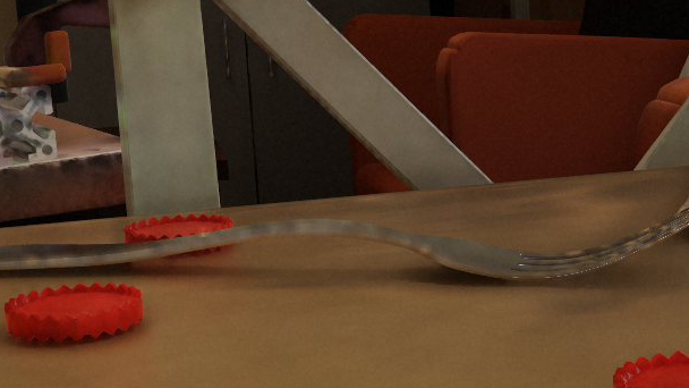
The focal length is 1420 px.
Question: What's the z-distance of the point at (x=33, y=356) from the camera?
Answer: About 31.0 cm.

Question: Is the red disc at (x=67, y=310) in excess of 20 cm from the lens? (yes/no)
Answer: Yes.

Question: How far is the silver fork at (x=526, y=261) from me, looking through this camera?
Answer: That's 36.4 cm.

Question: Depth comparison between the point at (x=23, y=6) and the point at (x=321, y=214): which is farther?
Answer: Probably the point at (x=23, y=6).

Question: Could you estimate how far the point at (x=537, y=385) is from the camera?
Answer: 27.1 cm, roughly.

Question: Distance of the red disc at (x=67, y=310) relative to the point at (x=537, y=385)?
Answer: Best guess: 11.7 cm.

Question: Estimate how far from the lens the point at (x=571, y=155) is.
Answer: Close to 186.3 cm.

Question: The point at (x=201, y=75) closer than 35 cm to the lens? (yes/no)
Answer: No.

